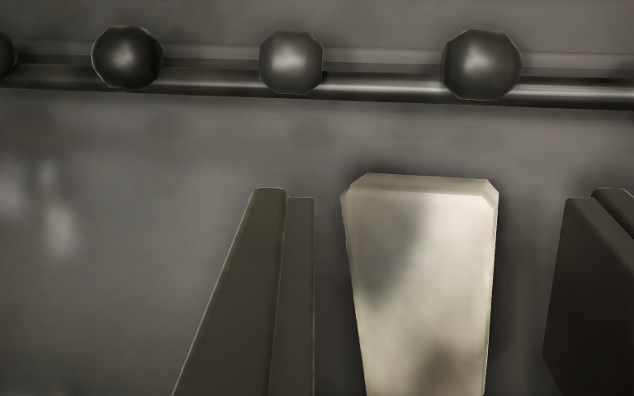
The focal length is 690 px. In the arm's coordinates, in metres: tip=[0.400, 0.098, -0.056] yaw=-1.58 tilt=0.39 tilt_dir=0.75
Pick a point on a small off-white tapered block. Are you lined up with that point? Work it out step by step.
Small off-white tapered block: at (404, 257)
Going straight down, the gripper lands at: (443, 257)
Error right in the image: about -0.005 m
Error up in the image: about 0.000 m
Image right, in the arm's axes = (cos(yaw), sin(yaw)) = (cos(-1.58), sin(-1.58)) = (-0.009, -1.000)
Image up, in the arm's axes = (-sin(yaw), cos(yaw)) = (1.000, -0.009)
Move = error right * image right + error up * image up = -0.005 * (-0.009, -1.000) + 0.000 * (1.000, -0.009) = (0.000, 0.005) m
Target = tip + move = (0.400, 0.098) + (0.000, 0.005) = (0.400, 0.103) m
Length of the move = sqrt(0.000^2 + 0.005^2) = 0.005 m
Lined up (within 0.02 m)? 0.005 < 0.02, so yes
